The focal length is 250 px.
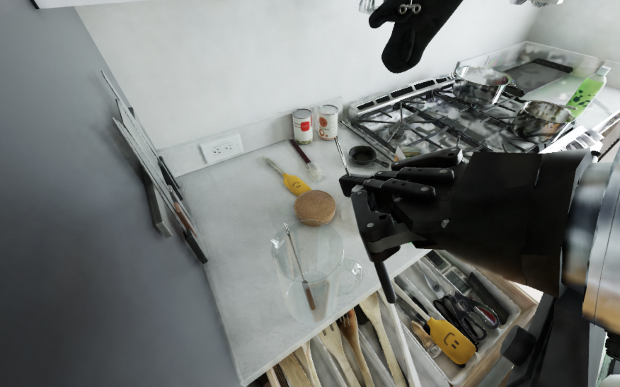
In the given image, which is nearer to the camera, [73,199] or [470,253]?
[470,253]

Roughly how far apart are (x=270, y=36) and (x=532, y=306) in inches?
39.89

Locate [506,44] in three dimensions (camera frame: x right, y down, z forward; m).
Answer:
(1.173, -0.886, 1.392)

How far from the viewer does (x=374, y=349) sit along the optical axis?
624mm

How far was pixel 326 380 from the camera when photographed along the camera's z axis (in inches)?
23.23

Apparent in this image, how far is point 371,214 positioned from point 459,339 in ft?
2.01

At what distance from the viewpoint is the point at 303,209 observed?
70.0 cm

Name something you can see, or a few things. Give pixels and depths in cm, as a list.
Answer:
- clear container (317, 264): 57.0 cm
- scissors (454, 298): 65.3 cm
- skewer (387, 281): 29.6 cm
- metal pot (533, 124): 80.9 cm
- spatula (442, 339): 58.8 cm
- steel pot (466, 85): 102.0 cm

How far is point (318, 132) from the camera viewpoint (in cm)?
101.1

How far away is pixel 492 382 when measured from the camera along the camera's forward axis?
47.7 centimetres

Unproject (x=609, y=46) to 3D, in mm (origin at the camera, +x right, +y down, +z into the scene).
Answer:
(1579, -776, 1189)

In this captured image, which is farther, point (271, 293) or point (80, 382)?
point (271, 293)

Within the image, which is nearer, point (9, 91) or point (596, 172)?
point (596, 172)

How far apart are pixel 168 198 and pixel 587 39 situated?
6.945ft

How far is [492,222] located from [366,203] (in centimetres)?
8.2

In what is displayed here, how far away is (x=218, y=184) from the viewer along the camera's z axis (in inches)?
32.55

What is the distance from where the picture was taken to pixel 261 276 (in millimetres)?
604

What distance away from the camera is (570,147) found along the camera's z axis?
0.84 m
